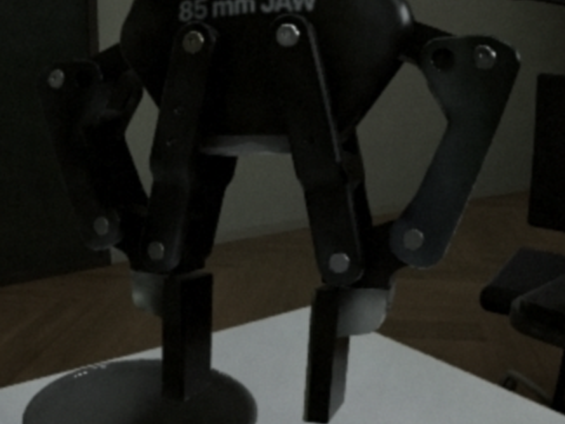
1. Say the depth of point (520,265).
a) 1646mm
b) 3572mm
a)
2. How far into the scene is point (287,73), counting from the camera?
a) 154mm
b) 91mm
a)
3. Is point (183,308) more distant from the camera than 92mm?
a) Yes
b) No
a)
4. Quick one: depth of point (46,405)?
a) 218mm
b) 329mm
a)
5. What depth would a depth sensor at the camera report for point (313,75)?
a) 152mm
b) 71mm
a)
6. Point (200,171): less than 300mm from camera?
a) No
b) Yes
b)
